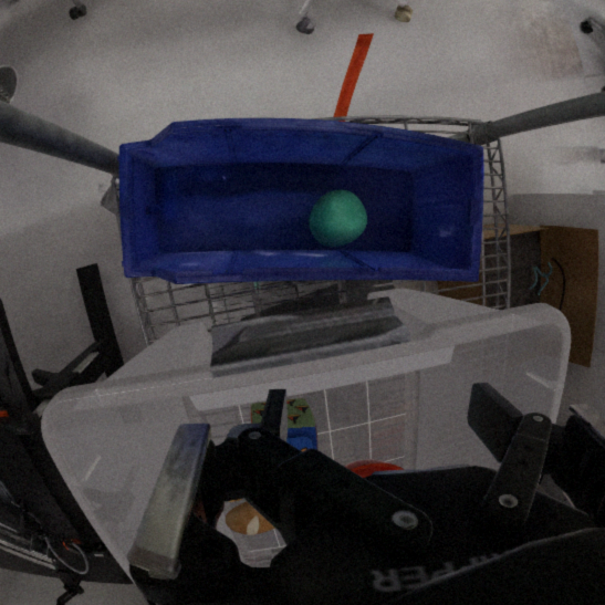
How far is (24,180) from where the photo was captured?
93.9 cm

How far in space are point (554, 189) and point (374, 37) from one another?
97.6 cm

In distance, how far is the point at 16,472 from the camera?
0.39 metres

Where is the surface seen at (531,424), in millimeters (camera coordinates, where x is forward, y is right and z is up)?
(100, 80, -41)

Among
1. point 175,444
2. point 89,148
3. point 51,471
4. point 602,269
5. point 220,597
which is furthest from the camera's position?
point 602,269

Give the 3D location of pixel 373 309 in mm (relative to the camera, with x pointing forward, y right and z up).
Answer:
(214, 44, -4)

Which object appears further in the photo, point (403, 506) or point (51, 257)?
point (51, 257)

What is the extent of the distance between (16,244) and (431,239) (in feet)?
4.42

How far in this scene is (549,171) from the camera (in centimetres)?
119.8

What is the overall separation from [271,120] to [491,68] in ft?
4.55

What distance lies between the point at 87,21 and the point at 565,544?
1.57 metres

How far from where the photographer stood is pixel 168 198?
0.39 meters

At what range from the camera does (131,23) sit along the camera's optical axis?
87.1 cm

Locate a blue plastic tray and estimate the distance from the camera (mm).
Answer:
(420, 229), 416 mm

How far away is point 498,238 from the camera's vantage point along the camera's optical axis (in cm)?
48.3

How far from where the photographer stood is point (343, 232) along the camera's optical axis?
0.37m

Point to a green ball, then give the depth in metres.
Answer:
(336, 225), 0.366 metres

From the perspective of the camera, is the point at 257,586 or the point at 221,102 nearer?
the point at 257,586

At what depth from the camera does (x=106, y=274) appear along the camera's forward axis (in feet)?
3.50
